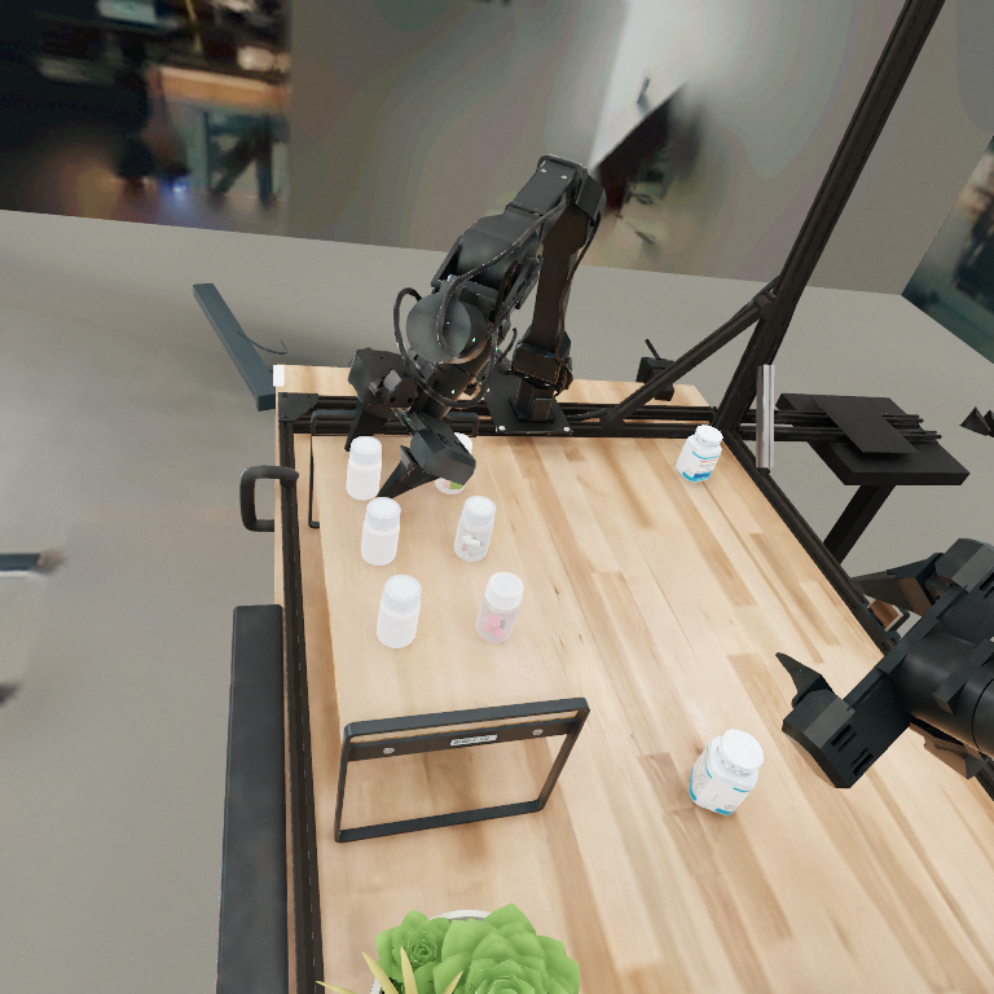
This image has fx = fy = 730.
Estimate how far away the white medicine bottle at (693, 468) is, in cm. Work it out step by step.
Real size ≈ 6.3 cm
Edges: (688, 481), (703, 446)
Size in the image = √((703 - 688)² + (481 - 446)²) = 38 px
Distance = focal length × real size / size in the image = 730 × 6.3 / 38 = 121.0 cm
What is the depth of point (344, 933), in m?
0.589
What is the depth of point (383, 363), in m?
0.679
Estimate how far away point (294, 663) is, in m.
0.753
